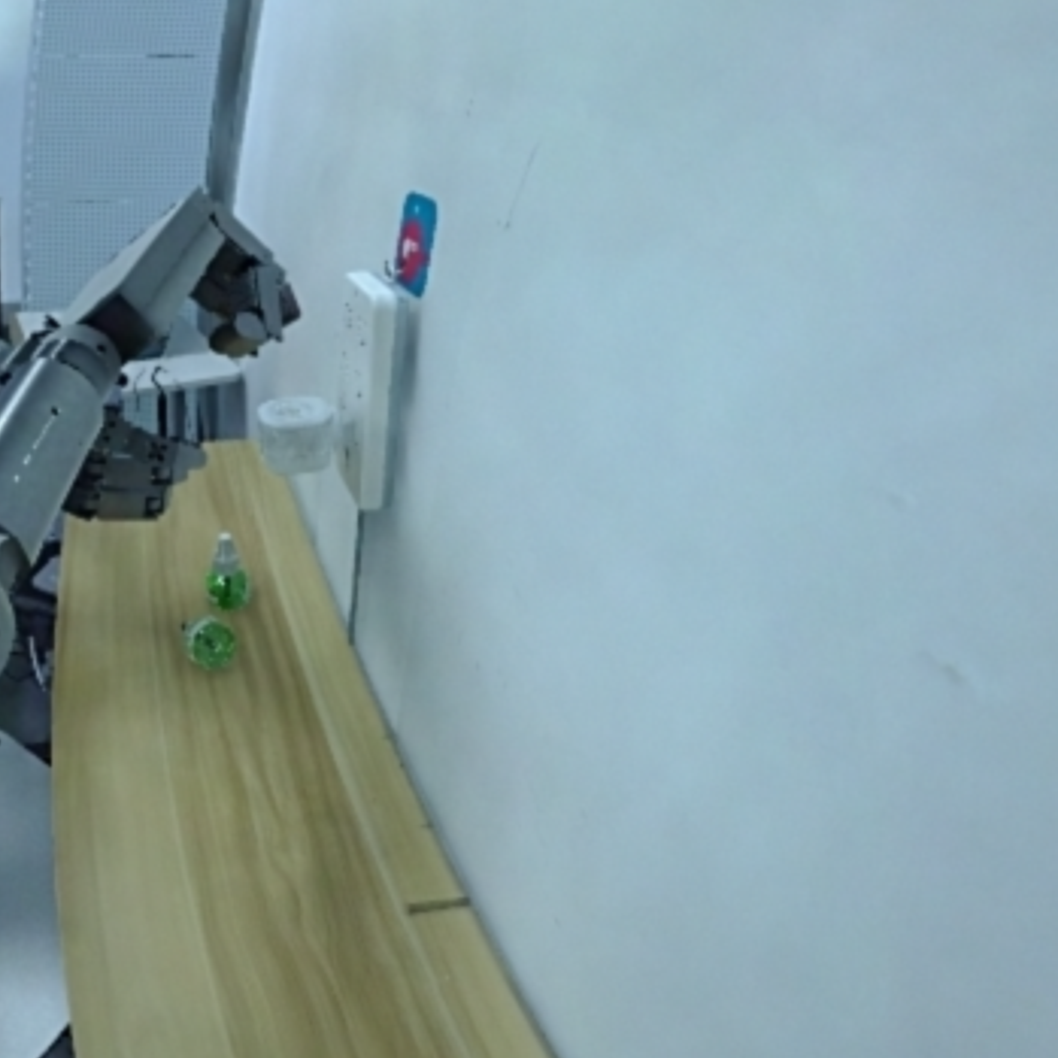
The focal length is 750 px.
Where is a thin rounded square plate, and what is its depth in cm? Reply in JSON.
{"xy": [413, 216], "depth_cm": 53.6}
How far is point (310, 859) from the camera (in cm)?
50.9
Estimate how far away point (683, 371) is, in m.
0.288
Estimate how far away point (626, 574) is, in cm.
33.0
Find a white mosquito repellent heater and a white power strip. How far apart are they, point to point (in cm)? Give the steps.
White mosquito repellent heater: pixel (304, 438), depth ~ 54.1 cm
White power strip: pixel (362, 471), depth ~ 57.5 cm
Difference across the image ~ 4.4 cm
Depth difference = 57.5 - 54.1 = 3.4 cm
Straight-line distance = sqrt(difference across the image**2 + depth difference**2) = sqrt(4.4**2 + 3.4**2) = 5.6 cm
